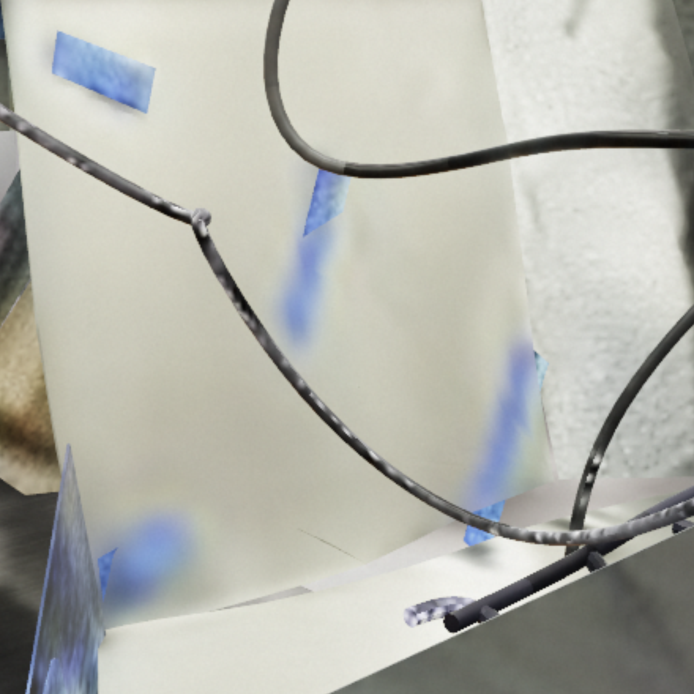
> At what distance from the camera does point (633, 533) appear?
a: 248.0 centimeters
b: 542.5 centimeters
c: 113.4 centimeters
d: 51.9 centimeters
d
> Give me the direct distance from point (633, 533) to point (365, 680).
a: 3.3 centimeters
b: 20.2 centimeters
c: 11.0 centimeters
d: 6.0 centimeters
c
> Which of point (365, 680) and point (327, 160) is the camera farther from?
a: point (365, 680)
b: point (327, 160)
b
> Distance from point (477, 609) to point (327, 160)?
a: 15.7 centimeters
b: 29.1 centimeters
a
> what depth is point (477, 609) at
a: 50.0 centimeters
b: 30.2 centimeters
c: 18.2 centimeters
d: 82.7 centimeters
a
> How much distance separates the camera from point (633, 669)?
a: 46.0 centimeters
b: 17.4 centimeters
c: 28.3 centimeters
a
